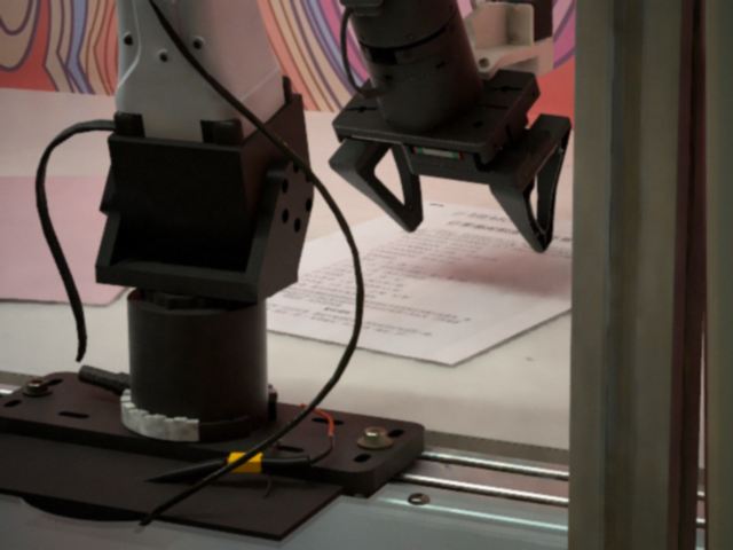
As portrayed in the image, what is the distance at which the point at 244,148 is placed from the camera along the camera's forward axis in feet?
2.974

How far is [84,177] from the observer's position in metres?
1.487

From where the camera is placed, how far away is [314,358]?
1.085 meters

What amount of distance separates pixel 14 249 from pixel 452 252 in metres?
0.267

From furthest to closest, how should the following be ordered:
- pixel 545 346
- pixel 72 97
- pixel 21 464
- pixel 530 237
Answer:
pixel 72 97 → pixel 530 237 → pixel 545 346 → pixel 21 464

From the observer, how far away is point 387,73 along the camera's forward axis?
112.0 centimetres

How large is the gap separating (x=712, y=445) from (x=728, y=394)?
1.5cm

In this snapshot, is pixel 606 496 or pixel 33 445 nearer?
pixel 606 496

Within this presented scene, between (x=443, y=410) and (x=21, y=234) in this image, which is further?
(x=21, y=234)

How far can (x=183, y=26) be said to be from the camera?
0.893 meters

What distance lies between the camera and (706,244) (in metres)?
0.564

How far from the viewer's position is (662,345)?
0.573 meters

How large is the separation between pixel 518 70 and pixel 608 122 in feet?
2.148

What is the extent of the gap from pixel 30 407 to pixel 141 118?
0.154 metres

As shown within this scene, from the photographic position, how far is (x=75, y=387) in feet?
3.312

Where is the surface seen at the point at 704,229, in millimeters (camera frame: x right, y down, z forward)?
(90, -12, 562)

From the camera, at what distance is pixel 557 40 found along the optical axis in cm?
169.1

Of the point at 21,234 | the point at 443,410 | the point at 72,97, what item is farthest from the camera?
the point at 72,97

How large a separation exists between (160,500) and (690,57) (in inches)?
15.76

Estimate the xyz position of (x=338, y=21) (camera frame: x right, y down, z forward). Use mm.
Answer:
(-23, -212, 1768)

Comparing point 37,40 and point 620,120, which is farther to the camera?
point 37,40

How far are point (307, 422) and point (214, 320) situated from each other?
71 millimetres

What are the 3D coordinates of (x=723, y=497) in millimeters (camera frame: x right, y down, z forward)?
(97, 61, 578)
